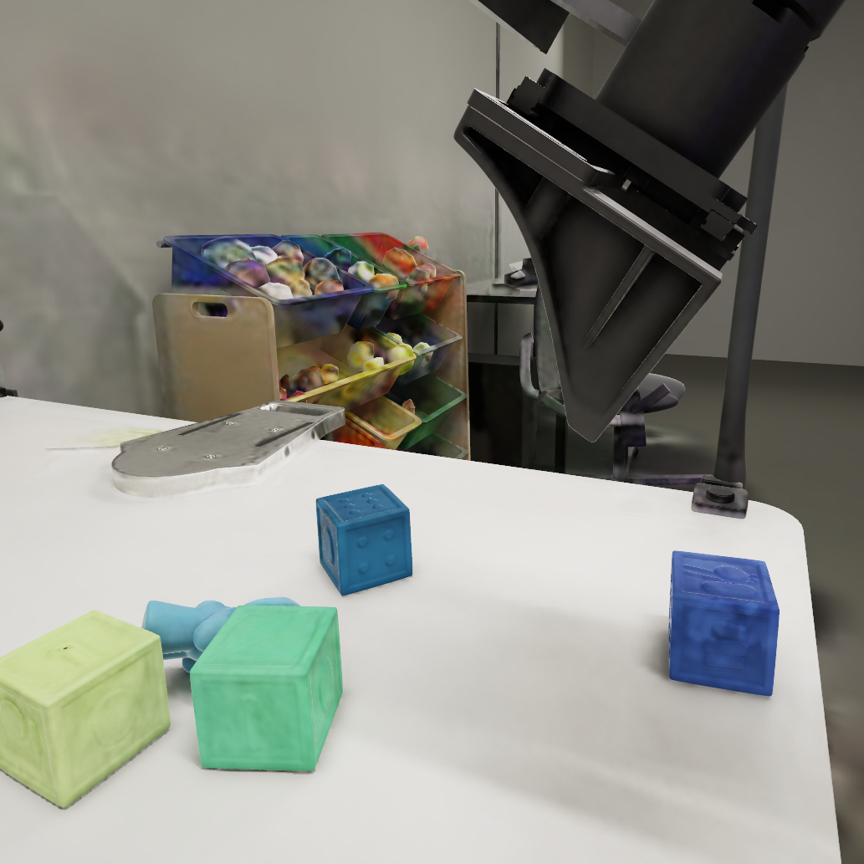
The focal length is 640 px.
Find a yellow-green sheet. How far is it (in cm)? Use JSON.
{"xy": [104, 437], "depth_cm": 79.5}
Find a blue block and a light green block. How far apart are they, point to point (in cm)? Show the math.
Blue block: pixel (708, 636), depth ≈ 35.2 cm
Light green block: pixel (78, 728), depth ≈ 28.8 cm
Difference across the image ≈ 30.4 cm
Depth difference = 35.2 - 28.8 = 6.4 cm
Straight-line distance = √(difference across the image² + depth difference²) = √(30.4² + 6.4²) = 31.1 cm
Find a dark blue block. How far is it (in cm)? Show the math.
Location: (347, 524)
Opposite edges: (354, 489), (375, 587)
Size in the image = √((375 - 354)² + (587 - 489)²) = 100 px
Real size ≈ 7.5 cm
Depth = focal length · real size / size in the image = 640 · 7.5 / 100 = 48.0 cm
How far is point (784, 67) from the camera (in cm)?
21.8
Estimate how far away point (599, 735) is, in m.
0.325
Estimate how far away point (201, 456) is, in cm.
67.1
